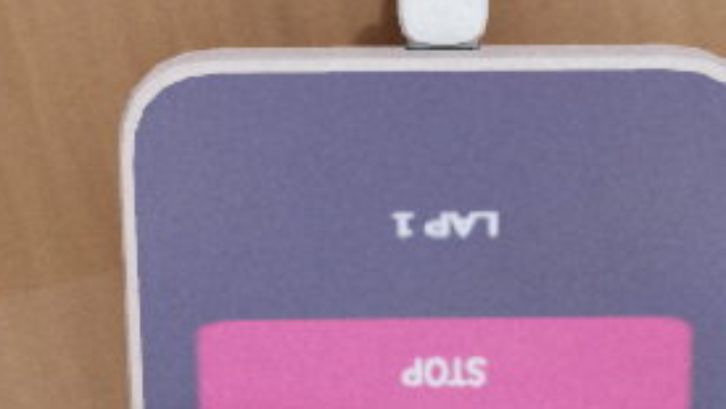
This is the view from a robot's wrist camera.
In camera coordinates, the smartphone at (444, 346) has a depth of 20.9 centimeters.
From the viewpoint of this photo, the point at (700, 188) is 20.5 centimeters away.
Along the camera's viewing axis, the point at (347, 56) is 20.4 centimeters out.
Relative to the camera, the point at (363, 207) sits at a depth of 20.6 centimeters.
The point at (547, 304) has a depth from the camera of 20.8 centimeters.
